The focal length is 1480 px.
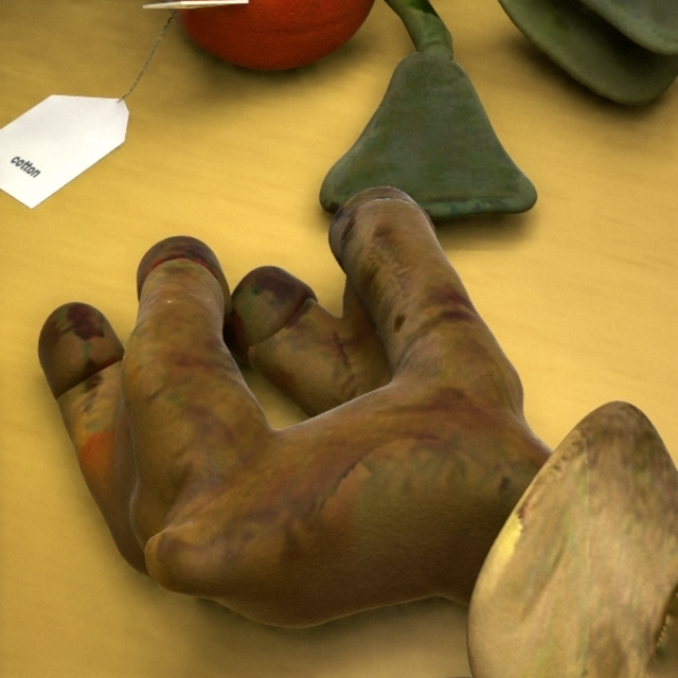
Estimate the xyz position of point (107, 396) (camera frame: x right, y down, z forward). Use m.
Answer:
(-0.060, 0.015, 0.386)

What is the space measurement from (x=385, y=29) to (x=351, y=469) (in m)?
0.240

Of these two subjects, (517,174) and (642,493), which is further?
(517,174)

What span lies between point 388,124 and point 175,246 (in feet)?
0.350

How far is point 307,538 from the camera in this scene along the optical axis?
32.4 centimetres

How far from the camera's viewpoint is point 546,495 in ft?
0.996

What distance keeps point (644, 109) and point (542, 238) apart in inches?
2.93

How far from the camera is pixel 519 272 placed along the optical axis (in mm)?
450

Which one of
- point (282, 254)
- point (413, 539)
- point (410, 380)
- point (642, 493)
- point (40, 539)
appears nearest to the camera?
point (642, 493)

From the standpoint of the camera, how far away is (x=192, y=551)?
31.9 cm

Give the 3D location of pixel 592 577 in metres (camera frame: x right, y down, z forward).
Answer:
(0.053, 0.050, 0.307)

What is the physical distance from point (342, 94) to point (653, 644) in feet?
0.809

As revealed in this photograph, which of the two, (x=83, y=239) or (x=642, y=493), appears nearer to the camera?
(x=642, y=493)

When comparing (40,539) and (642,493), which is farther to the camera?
(40,539)

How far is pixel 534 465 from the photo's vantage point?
0.336 meters

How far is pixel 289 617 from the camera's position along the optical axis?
337 millimetres

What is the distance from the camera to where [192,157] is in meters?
0.478

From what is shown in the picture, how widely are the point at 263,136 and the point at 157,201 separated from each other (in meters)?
0.045

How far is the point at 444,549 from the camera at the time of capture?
339mm

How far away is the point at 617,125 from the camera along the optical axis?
496 millimetres

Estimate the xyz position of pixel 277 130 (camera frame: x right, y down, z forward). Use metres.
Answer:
(-0.020, -0.069, 0.488)

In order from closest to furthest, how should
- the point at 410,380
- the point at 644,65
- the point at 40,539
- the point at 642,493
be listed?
the point at 642,493, the point at 410,380, the point at 40,539, the point at 644,65

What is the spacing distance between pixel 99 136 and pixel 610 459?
0.773 ft
